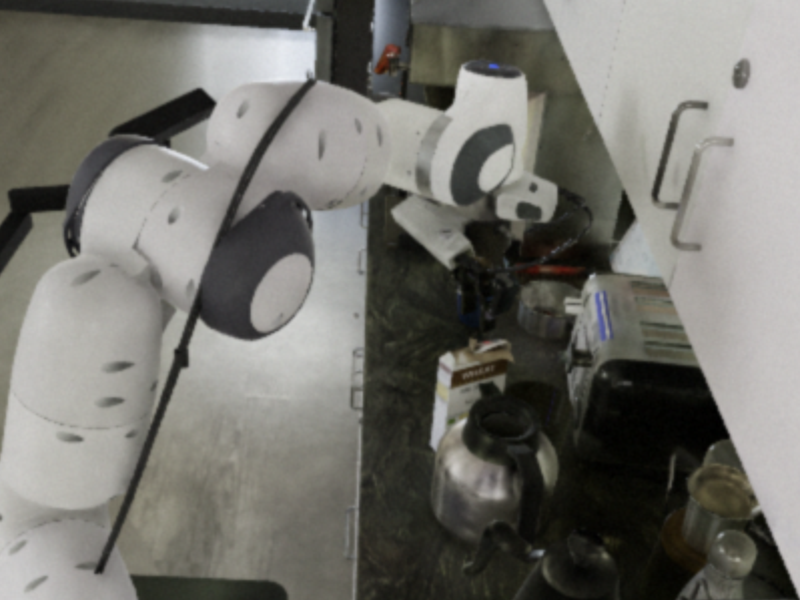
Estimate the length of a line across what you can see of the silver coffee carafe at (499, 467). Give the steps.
Actual size ≈ 15.7 cm
Endpoints: (437, 453), (555, 480)
Apparent size = √((555 − 437)² + (480 − 453)²) = 121 px
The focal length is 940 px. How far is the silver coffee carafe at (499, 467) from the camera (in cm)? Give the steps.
Distance = focal length × actual size ÷ apparent size = 940 × 15.7 ÷ 121 = 122.0 cm
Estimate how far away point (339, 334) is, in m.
3.111
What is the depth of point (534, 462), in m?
1.153
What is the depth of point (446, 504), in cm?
124.9
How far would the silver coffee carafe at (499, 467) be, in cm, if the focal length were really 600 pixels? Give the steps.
Distance = focal length × actual size ÷ apparent size = 600 × 15.7 ÷ 121 = 77.9 cm
